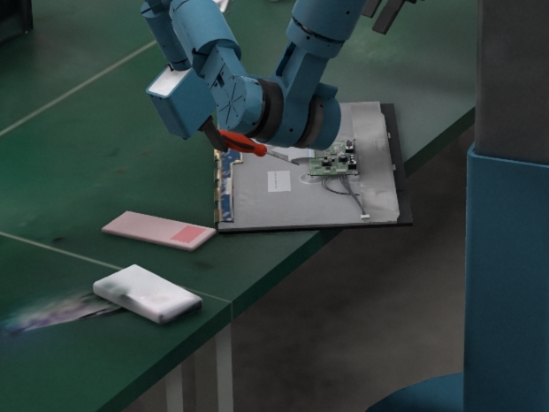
Prompt: Need depth of the pink rectangular block seen at <189, 239> from the camera.
Response: Approx. 11.8 ft

Prompt: Relative to the camera, is point <270, 227> nearer than point <371, 347>? (Y/N)
Response: Y

Prompt: I'd like the distance from the camera to point <287, 404>.
Response: Approx. 15.1 ft

Prompt: Is point <269, 364> more remote from the camera than point <167, 117>? (Y/N)
Response: Y

Prompt: What distance is point <31, 198> from the camera at?
Response: Approx. 12.3 ft

